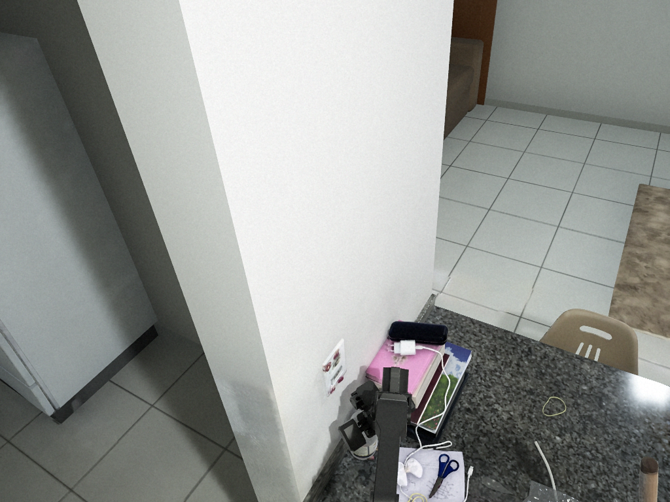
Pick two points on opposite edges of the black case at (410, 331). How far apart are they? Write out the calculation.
Physical span ~ 15.9 cm
Opposite edges: (389, 330), (448, 335)
Span in pixels = sqrt((448 - 389)**2 + (335 - 330)**2) = 59 px
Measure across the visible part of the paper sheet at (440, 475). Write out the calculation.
Physical span ~ 14.7 cm
Opposite edges: (406, 475), (464, 475)
Span in pixels = 464 - 406 = 58 px
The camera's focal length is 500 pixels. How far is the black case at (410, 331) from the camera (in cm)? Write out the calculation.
Depth = focal length * physical span / span in pixels = 500 * 15.9 / 59 = 134.7 cm
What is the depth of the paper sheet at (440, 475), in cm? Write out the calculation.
Depth = focal length * physical span / span in pixels = 500 * 14.7 / 58 = 126.7 cm
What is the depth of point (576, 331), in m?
1.684
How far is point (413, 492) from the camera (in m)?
1.255
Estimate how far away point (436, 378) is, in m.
1.389
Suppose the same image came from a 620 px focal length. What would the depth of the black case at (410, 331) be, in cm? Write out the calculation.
Depth = focal length * physical span / span in pixels = 620 * 15.9 / 59 = 167.1 cm
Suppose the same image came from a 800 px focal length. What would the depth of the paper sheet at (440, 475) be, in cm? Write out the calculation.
Depth = focal length * physical span / span in pixels = 800 * 14.7 / 58 = 202.8 cm
